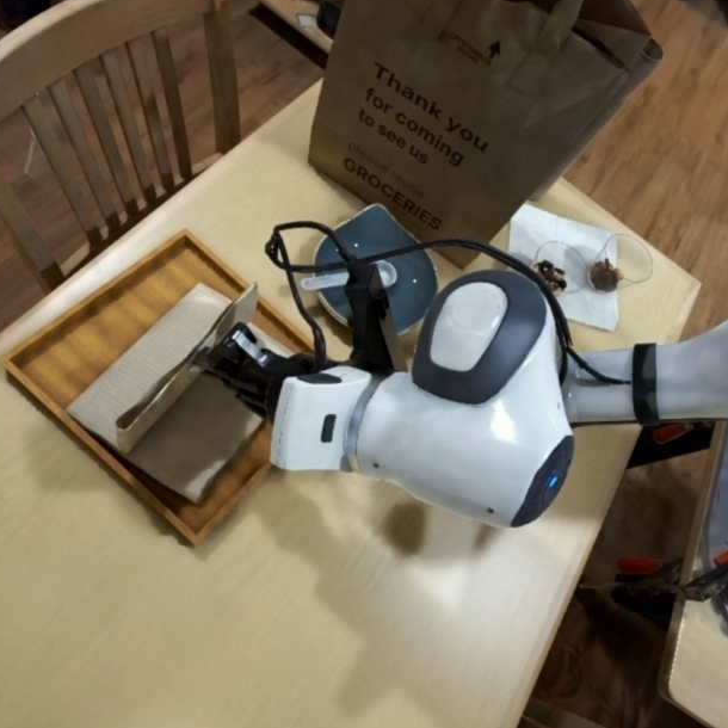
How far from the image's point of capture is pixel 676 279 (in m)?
0.94

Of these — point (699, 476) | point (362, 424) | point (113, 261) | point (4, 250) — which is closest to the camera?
point (362, 424)

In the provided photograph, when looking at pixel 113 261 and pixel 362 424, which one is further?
pixel 113 261

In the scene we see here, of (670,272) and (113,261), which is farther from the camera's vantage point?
(670,272)

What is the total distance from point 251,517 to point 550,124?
561mm

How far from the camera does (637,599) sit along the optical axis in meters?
1.34

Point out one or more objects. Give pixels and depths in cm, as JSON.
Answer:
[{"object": "wooden chair", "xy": [28, 47], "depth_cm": 64.8}, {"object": "wooden tray", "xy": [50, 362], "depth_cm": 60.3}]

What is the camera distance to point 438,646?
1.981 feet

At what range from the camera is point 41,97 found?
1632mm

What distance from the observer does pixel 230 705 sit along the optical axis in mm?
531

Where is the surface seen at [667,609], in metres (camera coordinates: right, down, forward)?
(0.745, 0.602, 1.263)

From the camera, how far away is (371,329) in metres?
0.44

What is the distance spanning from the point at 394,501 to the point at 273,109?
5.410 feet

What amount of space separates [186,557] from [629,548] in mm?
1468

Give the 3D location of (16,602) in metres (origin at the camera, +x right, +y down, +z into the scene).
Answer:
(-0.347, 0.238, 0.518)

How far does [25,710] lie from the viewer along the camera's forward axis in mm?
488

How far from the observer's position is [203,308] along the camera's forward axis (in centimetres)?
65.9

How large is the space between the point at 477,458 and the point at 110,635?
44.3 cm
